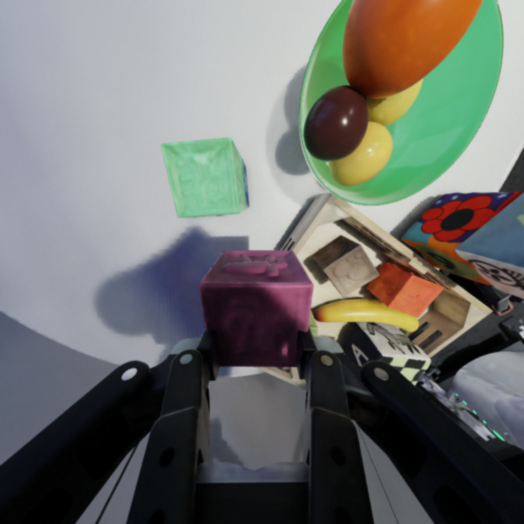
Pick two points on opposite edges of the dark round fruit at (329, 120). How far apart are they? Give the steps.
Real size ≈ 5.1 cm
Edges: (309, 110), (363, 137)
Size in pixels = sqrt((363 - 309)^2 + (137 - 110)^2) = 60 px
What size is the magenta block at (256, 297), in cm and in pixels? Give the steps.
Real size ≈ 7.3 cm
Edges: (256, 250), (256, 366)
Size in pixels = 366 - 250 = 116 px
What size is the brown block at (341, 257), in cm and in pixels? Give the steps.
Real size ≈ 7.5 cm
Edges: (330, 242), (361, 286)
Size in pixels = sqrt((361 - 330)^2 + (286 - 242)^2) = 54 px
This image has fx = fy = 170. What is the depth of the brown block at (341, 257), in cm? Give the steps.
Depth = focal length * real size / size in pixels = 170 * 7.5 / 54 = 23.6 cm
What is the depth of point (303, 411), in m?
1.05
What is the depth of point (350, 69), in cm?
11.9
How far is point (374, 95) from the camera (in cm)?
12.7
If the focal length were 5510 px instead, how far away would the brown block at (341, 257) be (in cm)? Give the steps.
Depth = focal length * real size / size in pixels = 5510 * 7.5 / 54 = 765.3 cm
